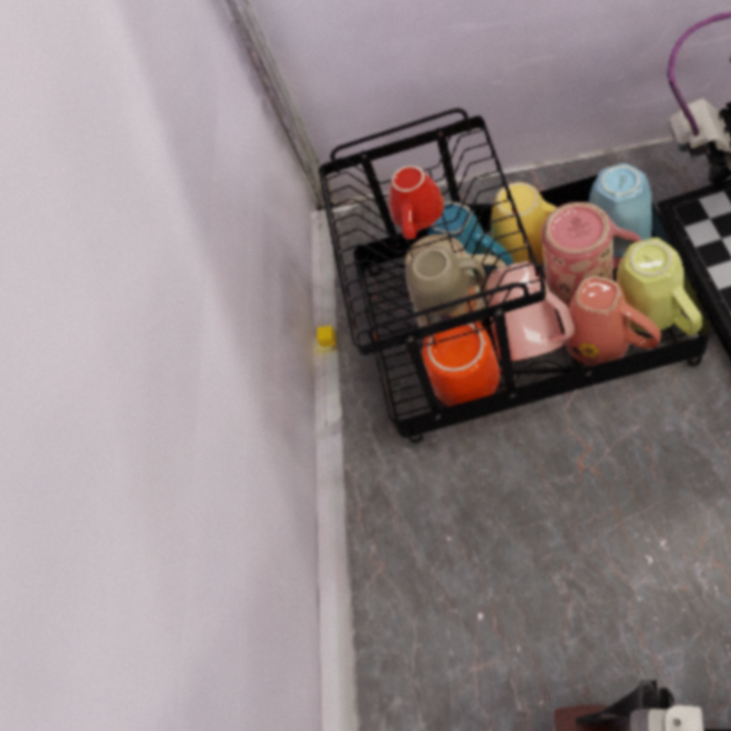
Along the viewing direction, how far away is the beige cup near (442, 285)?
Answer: 0.858m
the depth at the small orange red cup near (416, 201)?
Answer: 0.929m
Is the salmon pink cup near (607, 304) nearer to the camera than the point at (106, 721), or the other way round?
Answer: The point at (106, 721)
